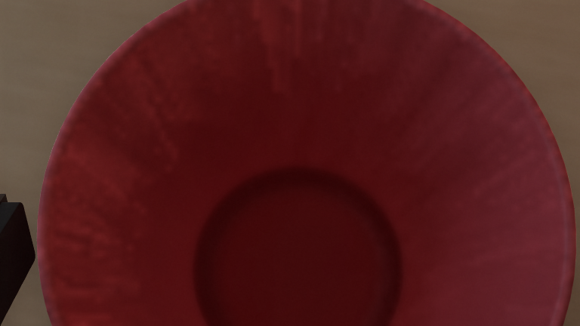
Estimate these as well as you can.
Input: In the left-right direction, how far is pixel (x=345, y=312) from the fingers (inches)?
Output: 0.4 in to the right
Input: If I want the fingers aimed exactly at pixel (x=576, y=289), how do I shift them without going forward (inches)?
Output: 2.8 in to the right and 2.1 in down
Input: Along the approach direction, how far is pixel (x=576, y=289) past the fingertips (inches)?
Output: 1.8 in
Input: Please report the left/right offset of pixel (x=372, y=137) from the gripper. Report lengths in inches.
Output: 0.6 in to the right
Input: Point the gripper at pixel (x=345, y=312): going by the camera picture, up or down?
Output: down
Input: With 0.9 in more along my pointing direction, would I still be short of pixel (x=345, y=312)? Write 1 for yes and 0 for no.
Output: 1
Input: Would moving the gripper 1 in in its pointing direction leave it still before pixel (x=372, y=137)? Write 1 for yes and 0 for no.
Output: 1
